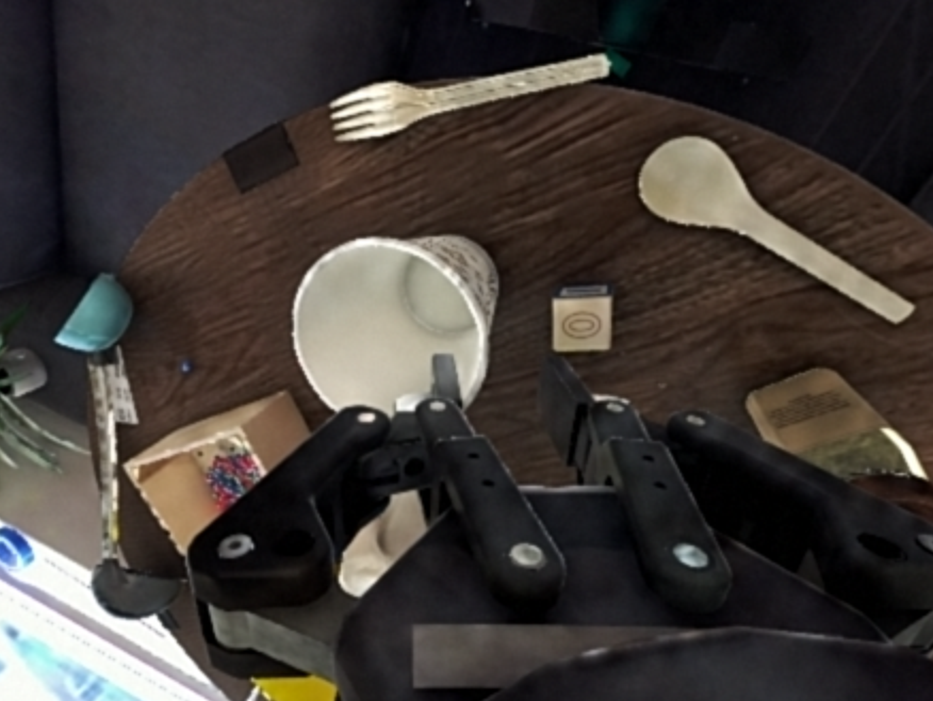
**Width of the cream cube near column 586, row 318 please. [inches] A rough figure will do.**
1 inch

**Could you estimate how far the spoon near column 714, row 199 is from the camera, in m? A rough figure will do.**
0.24 metres

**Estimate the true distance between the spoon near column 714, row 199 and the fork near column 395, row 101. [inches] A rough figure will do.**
7 inches

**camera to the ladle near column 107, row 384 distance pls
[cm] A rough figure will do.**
43 centimetres

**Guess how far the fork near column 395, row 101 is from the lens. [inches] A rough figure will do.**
10 inches

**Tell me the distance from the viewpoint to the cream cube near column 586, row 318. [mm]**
260 millimetres

